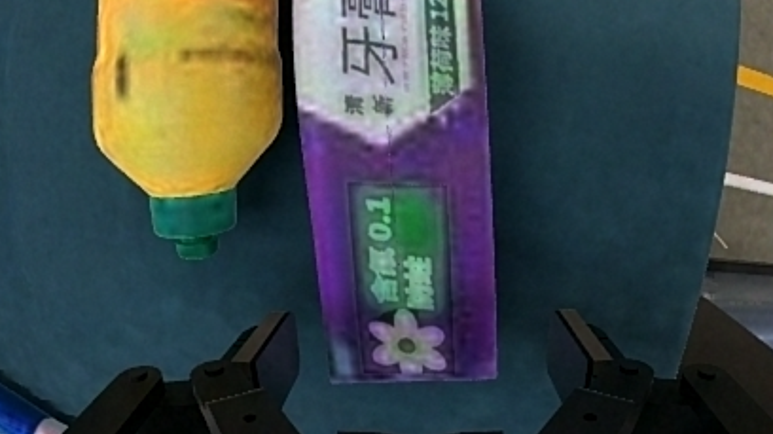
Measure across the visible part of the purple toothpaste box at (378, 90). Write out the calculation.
Actual span ≈ 5.1 cm
Edges: (295, 95), (485, 85)
Span in pixels = √((485 - 295)² + (95 - 85)²) = 190 px
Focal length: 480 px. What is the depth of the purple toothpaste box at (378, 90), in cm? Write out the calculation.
Depth = focal length × actual span / span in pixels = 480 × 5.1 / 190 = 12.9 cm
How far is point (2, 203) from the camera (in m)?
0.172
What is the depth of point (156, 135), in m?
0.107
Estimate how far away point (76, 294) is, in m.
0.183
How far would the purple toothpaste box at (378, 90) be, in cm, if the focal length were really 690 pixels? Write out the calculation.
Depth = focal length × actual span / span in pixels = 690 × 5.1 / 190 = 18.5 cm
